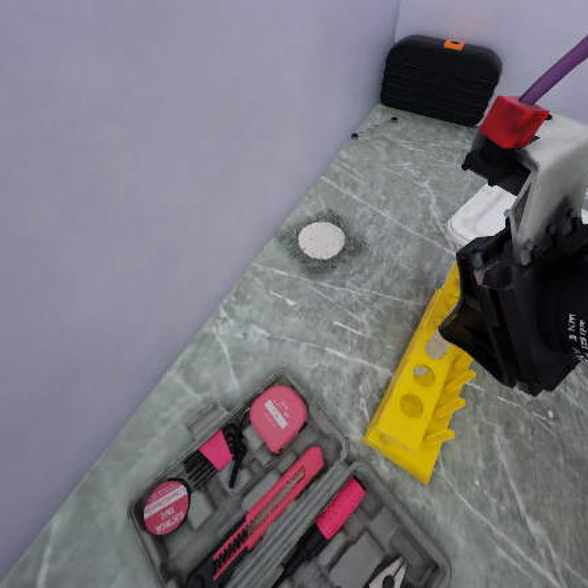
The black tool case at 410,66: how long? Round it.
24 centimetres.
